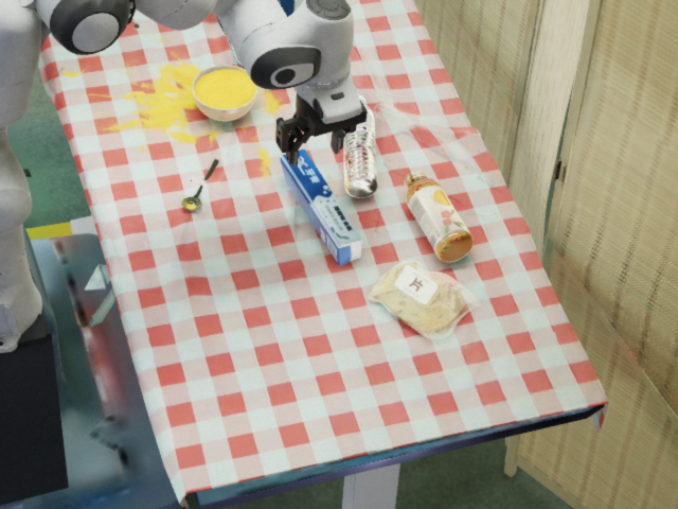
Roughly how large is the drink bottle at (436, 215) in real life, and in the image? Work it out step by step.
Real size ≈ 15.2 cm
Opposite edges: (416, 181), (461, 257)
Size in pixels = sqrt((461 - 416)^2 + (257 - 181)^2) = 88 px
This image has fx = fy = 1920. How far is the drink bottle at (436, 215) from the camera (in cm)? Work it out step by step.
Depth = focal length * real size / size in pixels = 1920 * 15.2 / 88 = 331.6 cm
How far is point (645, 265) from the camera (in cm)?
317.1
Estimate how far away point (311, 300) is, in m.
3.119
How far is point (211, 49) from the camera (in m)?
3.488
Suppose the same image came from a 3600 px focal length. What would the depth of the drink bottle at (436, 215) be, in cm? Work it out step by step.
Depth = focal length * real size / size in pixels = 3600 * 15.2 / 88 = 621.8 cm
